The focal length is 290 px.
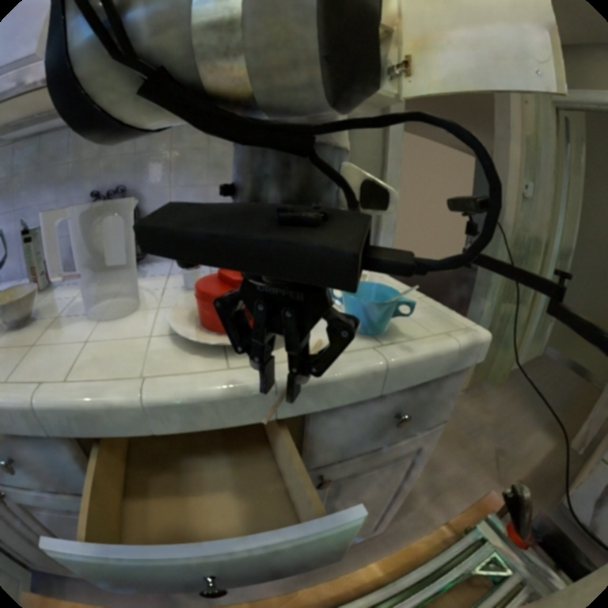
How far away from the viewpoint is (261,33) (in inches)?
2.60

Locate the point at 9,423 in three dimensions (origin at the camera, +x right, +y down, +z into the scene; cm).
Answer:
(-38.3, 15.5, 20.4)

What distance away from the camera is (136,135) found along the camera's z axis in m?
0.123

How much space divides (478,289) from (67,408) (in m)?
1.774

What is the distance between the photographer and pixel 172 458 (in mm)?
391

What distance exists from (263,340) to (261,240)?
0.141 m

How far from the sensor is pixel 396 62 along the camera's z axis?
0.524 meters

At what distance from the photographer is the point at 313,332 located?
17.16 inches

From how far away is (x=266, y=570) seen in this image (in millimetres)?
213

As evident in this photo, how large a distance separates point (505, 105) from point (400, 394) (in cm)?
163.0

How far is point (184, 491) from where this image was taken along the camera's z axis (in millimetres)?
338

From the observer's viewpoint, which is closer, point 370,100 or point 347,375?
point 347,375

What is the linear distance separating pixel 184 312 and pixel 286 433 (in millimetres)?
244

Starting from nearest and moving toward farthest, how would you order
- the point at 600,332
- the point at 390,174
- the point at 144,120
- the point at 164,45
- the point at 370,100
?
the point at 164,45 < the point at 144,120 < the point at 600,332 < the point at 370,100 < the point at 390,174

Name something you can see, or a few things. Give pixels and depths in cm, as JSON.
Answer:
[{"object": "translucent plastic pitcher", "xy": [93, 231], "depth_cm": 35.5}, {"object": "drawer", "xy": [146, 538], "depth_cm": 24.9}, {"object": "bowl", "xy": [23, 301], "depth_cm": 34.3}, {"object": "white plate", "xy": [188, 321], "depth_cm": 41.2}]

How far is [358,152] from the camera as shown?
87.0 centimetres

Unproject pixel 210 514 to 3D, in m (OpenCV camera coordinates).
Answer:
(-0.131, 0.295, 0.310)

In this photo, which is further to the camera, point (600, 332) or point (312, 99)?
point (600, 332)
